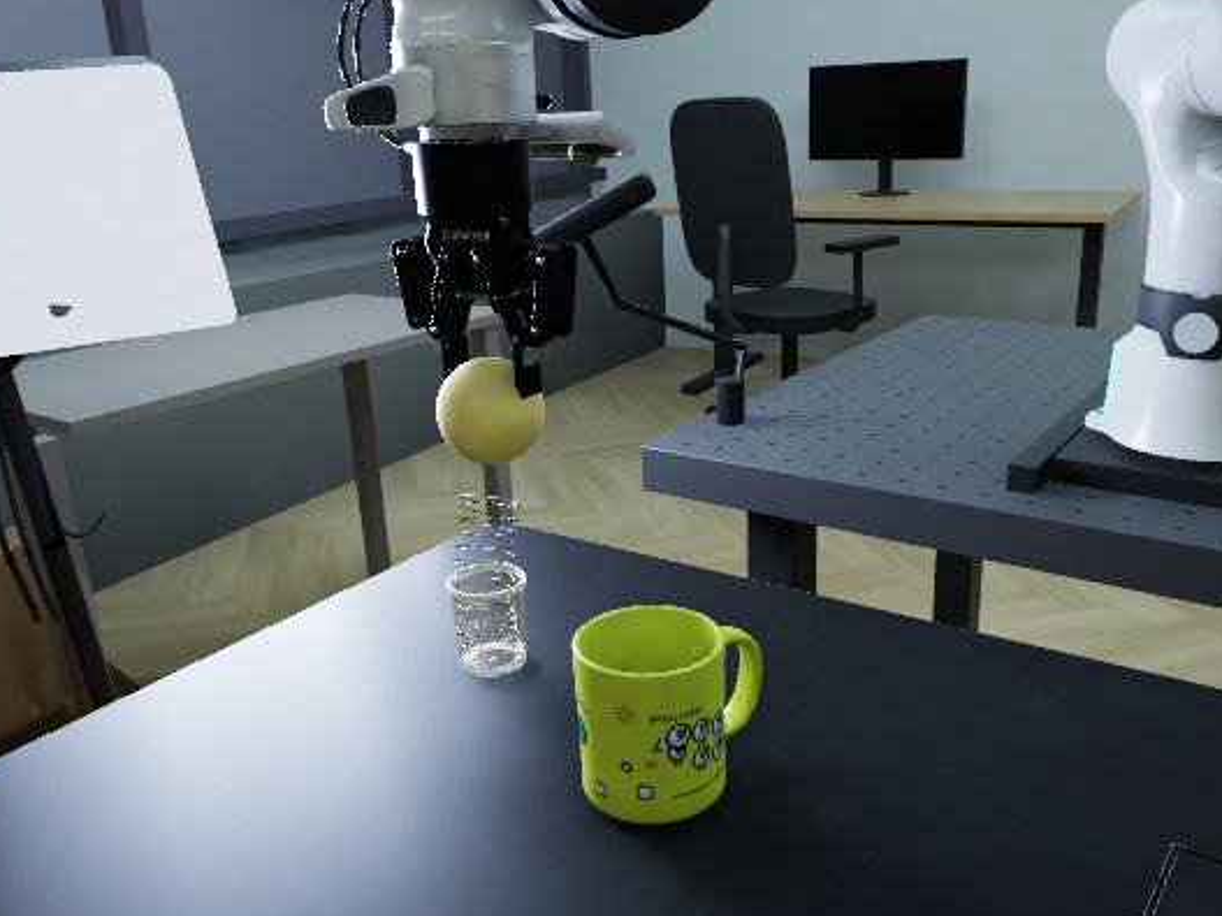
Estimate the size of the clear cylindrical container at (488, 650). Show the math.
Actual span: about 8.3 cm
Edges: (486, 563), (486, 677)
Span in the image = 677 - 563 = 114 px
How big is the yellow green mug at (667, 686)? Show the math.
Actual span: about 12.4 cm
Edges: (667, 605), (667, 822)
Span in the image = 822 - 605 = 217 px
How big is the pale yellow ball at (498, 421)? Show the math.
Actual span: about 7.2 cm
Edges: (450, 373), (526, 449)
Span in the image = sqrt((526 - 450)^2 + (449 - 373)^2) = 107 px
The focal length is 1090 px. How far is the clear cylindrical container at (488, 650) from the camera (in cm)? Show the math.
Distance from the camera = focal length * actual span / span in the image = 1090 * 8.3 / 114 = 79.4 cm
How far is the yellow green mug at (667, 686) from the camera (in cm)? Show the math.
Distance from the camera = focal length * actual span / span in the image = 1090 * 12.4 / 217 = 62.3 cm
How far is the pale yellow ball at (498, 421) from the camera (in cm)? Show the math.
Distance from the camera = focal length * actual span / span in the image = 1090 * 7.2 / 107 = 73.3 cm
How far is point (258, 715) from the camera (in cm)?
74.1
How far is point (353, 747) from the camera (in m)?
0.699
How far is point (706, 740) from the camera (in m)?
0.607
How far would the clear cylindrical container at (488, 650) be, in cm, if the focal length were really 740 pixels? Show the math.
Distance from the camera = focal length * actual span / span in the image = 740 * 8.3 / 114 = 53.9 cm
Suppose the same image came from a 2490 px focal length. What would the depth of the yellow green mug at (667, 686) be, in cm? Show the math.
Distance from the camera = focal length * actual span / span in the image = 2490 * 12.4 / 217 = 142.3 cm
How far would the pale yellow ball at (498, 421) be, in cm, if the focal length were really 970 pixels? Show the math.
Distance from the camera = focal length * actual span / span in the image = 970 * 7.2 / 107 = 65.3 cm
